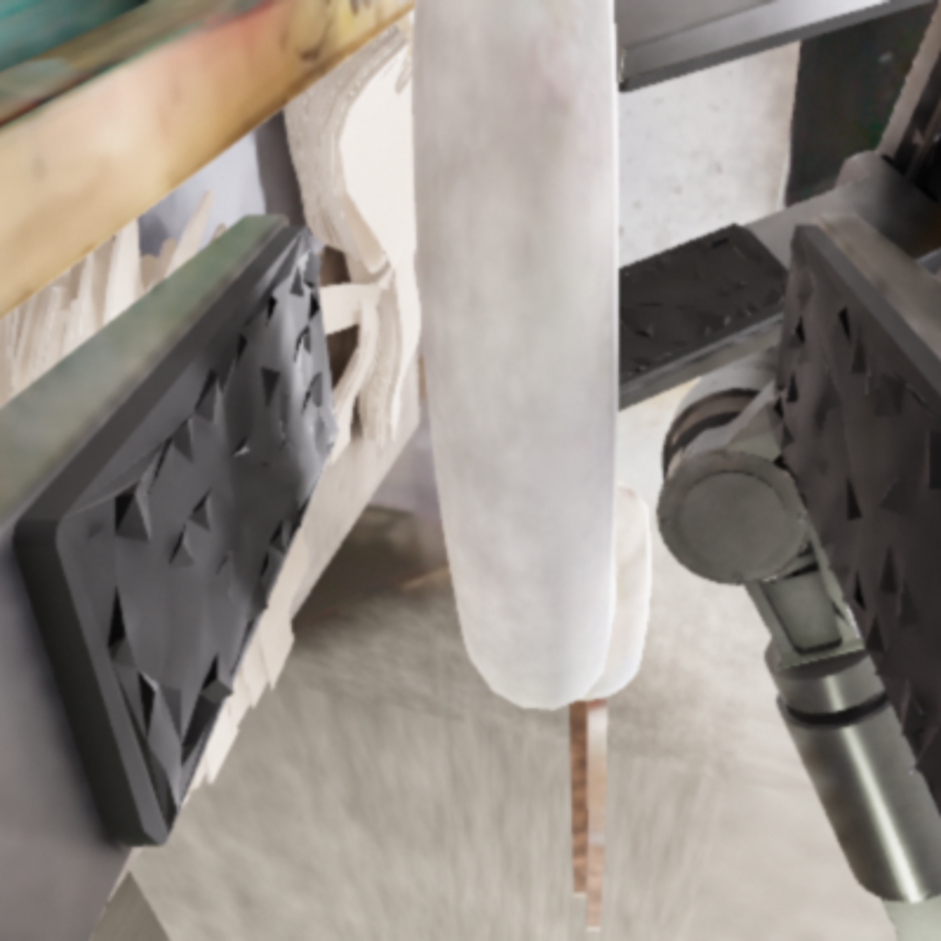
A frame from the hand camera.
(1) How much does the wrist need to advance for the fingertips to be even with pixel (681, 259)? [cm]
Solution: Around 7.5 cm to go.
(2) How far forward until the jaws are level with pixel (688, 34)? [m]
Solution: Estimated 0.021 m.
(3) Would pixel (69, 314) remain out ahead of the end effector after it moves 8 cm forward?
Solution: yes
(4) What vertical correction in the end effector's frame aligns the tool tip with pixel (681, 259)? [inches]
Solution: The up/down move of the end effector in its own frame that lines it up with pixel (681, 259) is 0.6 in down.
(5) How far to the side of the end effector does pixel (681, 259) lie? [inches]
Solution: For pixel (681, 259): 0.9 in right.
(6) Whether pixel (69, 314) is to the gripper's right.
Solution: no
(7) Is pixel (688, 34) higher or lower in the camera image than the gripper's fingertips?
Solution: Pixel (688, 34) is higher in the camera image.
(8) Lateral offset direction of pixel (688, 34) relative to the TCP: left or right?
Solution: From what I can see, right.
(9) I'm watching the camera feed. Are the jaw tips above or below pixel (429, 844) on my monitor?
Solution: The jaw tips appear above pixel (429, 844) in the picture.
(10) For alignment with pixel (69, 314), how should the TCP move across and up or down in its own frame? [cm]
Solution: The gripper should go 13.3 cm left and 5.6 cm down.
